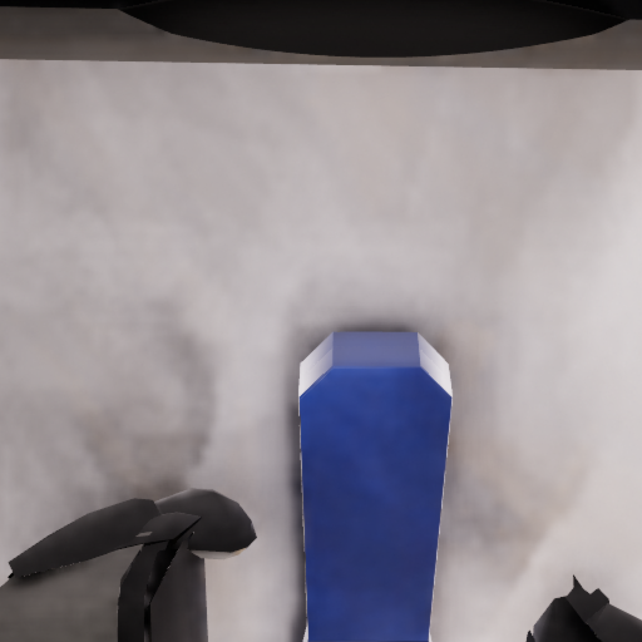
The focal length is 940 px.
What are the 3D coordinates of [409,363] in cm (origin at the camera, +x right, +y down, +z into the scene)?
(1.0, 0.5, 10.6)

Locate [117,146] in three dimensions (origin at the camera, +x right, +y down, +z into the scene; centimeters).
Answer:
(-2.2, -1.9, 10.1)

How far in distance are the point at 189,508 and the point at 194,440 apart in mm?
16

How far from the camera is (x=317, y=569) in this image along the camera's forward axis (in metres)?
0.129

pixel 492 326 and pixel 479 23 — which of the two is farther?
pixel 492 326

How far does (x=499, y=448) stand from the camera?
0.412 ft

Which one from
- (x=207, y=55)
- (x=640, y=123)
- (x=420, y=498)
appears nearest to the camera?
(x=207, y=55)

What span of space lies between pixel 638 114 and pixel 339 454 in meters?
0.052

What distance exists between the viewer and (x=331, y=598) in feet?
0.437

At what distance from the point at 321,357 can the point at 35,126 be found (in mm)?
41

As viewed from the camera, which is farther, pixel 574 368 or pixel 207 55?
pixel 574 368

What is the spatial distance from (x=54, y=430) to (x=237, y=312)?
0.104 feet

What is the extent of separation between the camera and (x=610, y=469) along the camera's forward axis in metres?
0.127

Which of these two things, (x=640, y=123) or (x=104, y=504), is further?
(x=104, y=504)

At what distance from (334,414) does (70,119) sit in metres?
0.044

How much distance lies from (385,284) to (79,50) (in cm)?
9.4

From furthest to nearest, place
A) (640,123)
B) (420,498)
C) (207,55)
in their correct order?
(420,498)
(640,123)
(207,55)

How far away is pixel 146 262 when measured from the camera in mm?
110

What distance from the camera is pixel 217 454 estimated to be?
5.01 inches

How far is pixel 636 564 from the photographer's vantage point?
138 mm

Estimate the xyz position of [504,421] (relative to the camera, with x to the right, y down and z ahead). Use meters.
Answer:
(0.024, 0.013, 0.123)

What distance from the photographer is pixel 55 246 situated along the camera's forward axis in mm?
109

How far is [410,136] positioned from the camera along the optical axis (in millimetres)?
100
